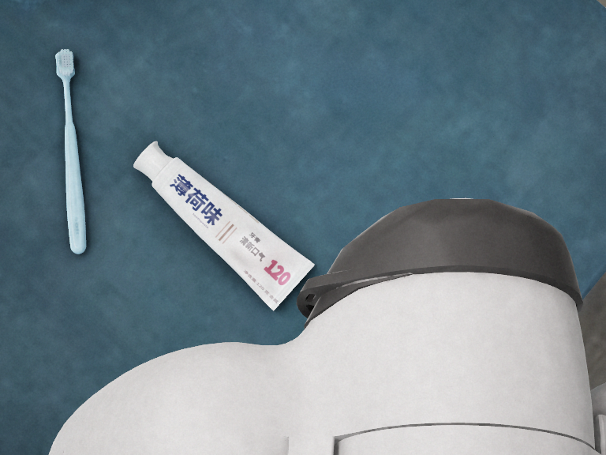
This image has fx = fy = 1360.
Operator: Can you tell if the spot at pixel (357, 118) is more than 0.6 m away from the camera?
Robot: Yes
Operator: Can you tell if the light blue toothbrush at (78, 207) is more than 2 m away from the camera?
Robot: No
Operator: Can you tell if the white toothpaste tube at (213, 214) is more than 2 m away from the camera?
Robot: No
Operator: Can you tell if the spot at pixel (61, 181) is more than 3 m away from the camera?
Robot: No
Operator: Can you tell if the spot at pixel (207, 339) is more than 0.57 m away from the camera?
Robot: Yes
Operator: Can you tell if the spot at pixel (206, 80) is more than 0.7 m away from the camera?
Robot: Yes
